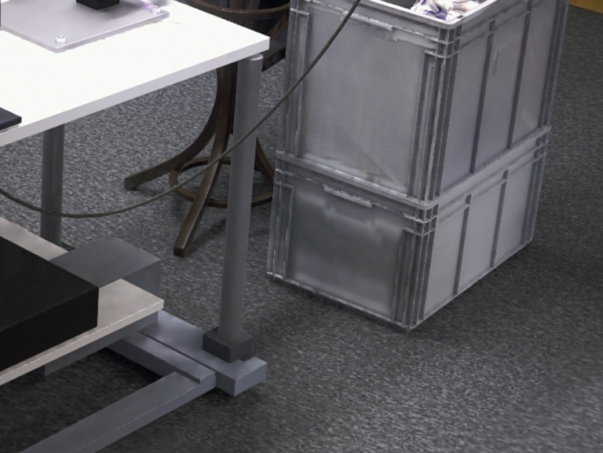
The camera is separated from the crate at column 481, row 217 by 443cm.
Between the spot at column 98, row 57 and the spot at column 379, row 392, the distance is 98cm.
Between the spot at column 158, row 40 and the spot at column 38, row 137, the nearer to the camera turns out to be the spot at column 158, row 40.
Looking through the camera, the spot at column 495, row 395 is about 409cm away.
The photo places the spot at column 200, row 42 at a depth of 368cm.
